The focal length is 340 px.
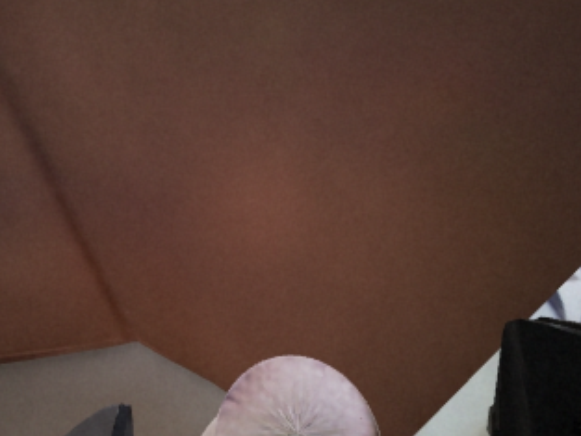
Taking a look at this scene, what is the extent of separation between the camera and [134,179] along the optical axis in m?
0.151

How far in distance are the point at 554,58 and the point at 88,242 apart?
236 millimetres

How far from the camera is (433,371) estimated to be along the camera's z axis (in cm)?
13.4

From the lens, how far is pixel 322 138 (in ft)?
0.301

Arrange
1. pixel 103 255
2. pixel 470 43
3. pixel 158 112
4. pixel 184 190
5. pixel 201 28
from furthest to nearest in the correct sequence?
pixel 103 255 > pixel 184 190 > pixel 158 112 > pixel 201 28 > pixel 470 43

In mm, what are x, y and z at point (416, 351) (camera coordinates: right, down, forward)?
(44, 48, 130)

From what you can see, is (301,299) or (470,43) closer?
(470,43)

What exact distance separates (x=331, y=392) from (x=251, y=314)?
0.355ft

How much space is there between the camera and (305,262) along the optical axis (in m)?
0.127

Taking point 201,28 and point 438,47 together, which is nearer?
point 438,47

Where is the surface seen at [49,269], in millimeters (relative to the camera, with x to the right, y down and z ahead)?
(-167, 36, 222)

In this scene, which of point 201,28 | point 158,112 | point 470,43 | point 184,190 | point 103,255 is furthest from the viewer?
point 103,255

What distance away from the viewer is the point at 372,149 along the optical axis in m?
0.087

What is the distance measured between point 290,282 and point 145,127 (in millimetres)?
84

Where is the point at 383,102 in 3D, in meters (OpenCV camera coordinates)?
(0.020, -0.026, 0.079)

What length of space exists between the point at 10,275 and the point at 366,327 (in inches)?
9.27

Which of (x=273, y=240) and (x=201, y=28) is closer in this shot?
(x=201, y=28)

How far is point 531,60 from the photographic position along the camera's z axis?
6.4 cm

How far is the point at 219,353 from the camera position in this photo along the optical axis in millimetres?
236

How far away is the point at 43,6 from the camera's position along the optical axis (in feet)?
0.357

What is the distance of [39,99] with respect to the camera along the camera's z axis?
141mm

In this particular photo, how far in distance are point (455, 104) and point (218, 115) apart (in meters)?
0.066
